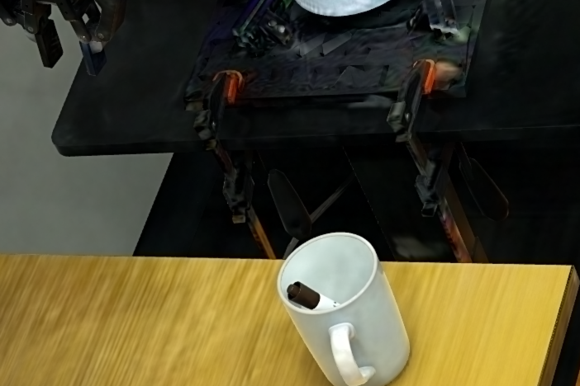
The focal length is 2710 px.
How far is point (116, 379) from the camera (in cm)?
246.5
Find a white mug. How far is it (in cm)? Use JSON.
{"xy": [365, 325], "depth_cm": 230.3}
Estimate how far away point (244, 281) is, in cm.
250.3
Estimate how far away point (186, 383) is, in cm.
243.8
